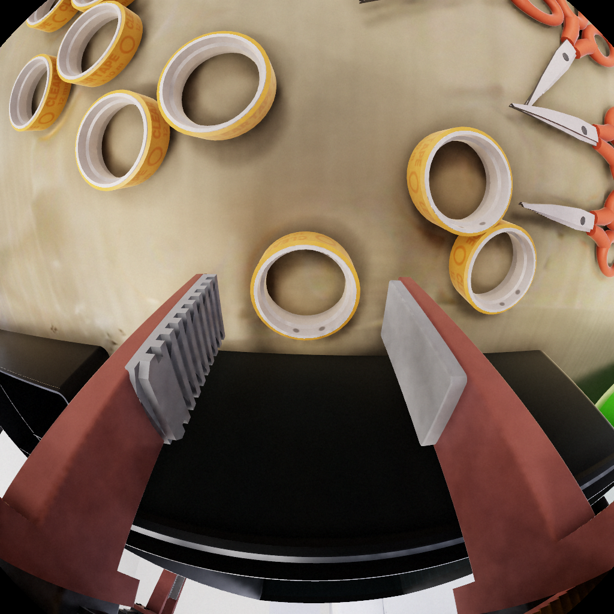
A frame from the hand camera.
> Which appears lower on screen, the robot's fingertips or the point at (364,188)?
the robot's fingertips
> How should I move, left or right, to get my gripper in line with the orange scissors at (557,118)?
right
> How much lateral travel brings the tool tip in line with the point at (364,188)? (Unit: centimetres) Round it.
2 centimetres to the right
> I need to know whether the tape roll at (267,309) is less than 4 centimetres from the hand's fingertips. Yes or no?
yes
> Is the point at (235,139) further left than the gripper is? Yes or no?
yes
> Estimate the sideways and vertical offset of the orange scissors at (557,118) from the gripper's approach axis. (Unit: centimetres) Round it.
10 centimetres to the right / 7 centimetres up
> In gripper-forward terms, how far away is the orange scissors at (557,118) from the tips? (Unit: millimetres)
approx. 14 millimetres
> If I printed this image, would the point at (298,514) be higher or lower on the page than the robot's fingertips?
lower
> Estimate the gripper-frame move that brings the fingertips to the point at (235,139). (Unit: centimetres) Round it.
2 centimetres to the left / 5 centimetres up / 2 centimetres forward
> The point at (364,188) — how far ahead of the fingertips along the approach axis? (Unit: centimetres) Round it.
approx. 2 centimetres
